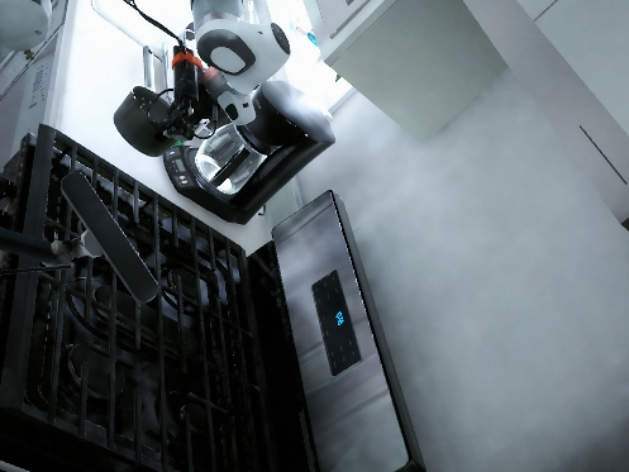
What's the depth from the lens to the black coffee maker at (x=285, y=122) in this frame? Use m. Maybe 2.08 m.
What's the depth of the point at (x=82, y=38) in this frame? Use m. Maybe 2.31 m.
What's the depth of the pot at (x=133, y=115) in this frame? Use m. Maybe 1.89 m.
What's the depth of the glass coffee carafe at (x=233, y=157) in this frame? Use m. Maybe 2.11 m.
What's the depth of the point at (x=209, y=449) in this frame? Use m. Maybe 1.53 m.
